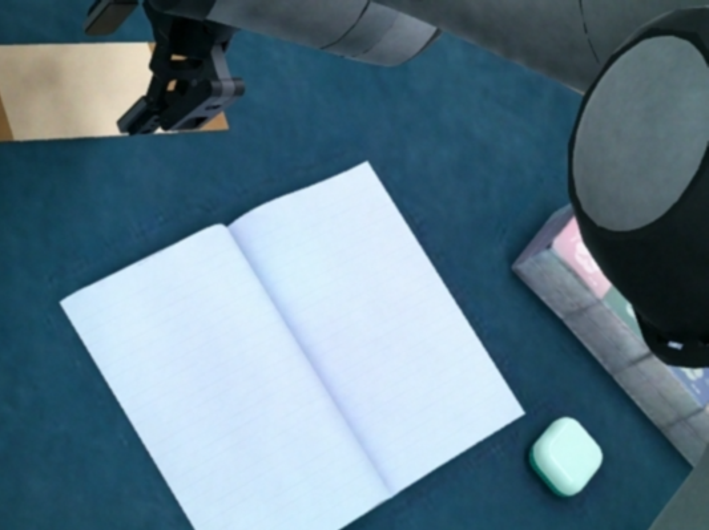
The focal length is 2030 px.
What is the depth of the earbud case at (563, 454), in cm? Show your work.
Physical span ~ 4.5 cm
Edge pixels: (542, 434), (589, 480)
Span in the image = sqrt((589 - 542)**2 + (480 - 434)**2) = 66 px
Depth = focal length * physical span / span in the image = 2030 * 4.5 / 66 = 138.4 cm
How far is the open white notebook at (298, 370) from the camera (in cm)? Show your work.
Physical span ~ 20.8 cm
Edge pixels: (211, 225), (379, 504)
Span in the image = sqrt((379 - 211)**2 + (504 - 225)**2) = 326 px
Depth = focal length * physical span / span in the image = 2030 * 20.8 / 326 = 129.5 cm
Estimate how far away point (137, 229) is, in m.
1.296
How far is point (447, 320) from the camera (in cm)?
140.2
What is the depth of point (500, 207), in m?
1.487
